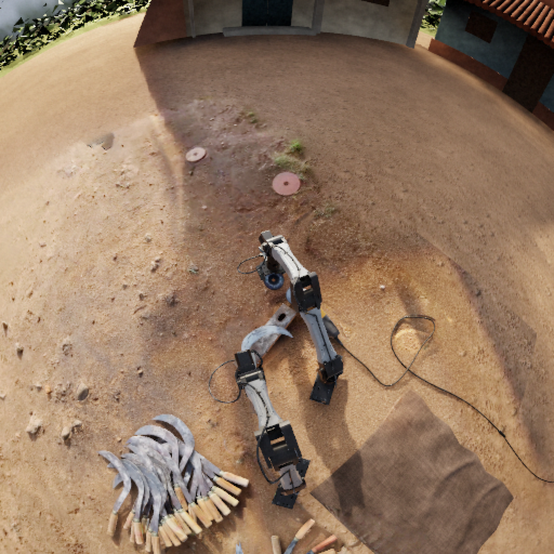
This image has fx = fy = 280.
The rusty metal bar @ (289,314) sits 1205 mm from the camera.
In camera coordinates, pixel (154,144) has a depth of 1871 mm.
The camera is separated from the brown mat @ (406,469) by 895 mm.
The rusty metal bar @ (289,314) and the sickle @ (132,472) sit about 943 mm from each other.
